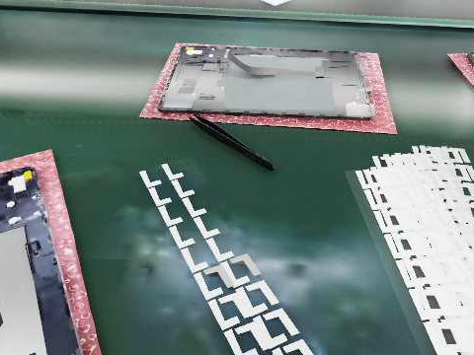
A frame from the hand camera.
* **fingertips to the white perforated strips located at x=385, y=206 (centimetres):** 34.5
* **lateral move to align with point x=11, y=323 (centimetres; use signs: + is left):** 16.5
* **forward distance from fingertips along the tool axis to point x=11, y=323 (centimetres):** 16.8
